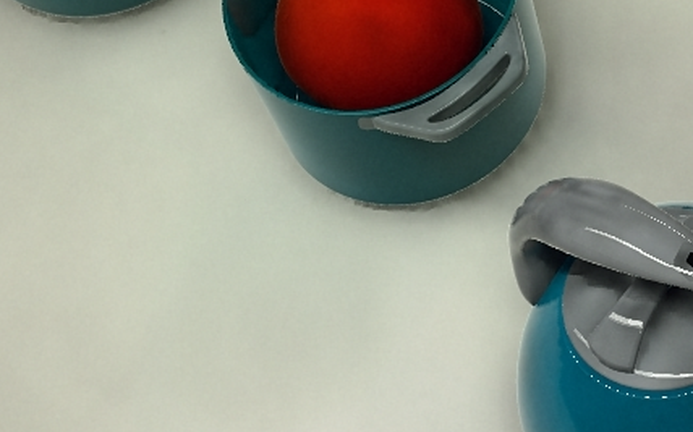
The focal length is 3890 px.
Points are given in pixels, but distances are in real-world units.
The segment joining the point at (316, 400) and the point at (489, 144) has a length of 0.1 meters.
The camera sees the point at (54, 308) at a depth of 1.5 meters.
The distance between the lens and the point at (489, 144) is 1.5 meters.
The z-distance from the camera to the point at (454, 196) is 1.5 meters.
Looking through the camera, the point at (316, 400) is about 1.5 meters away.
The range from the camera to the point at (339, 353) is 1.5 meters.
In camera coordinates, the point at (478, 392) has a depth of 1.4 meters.
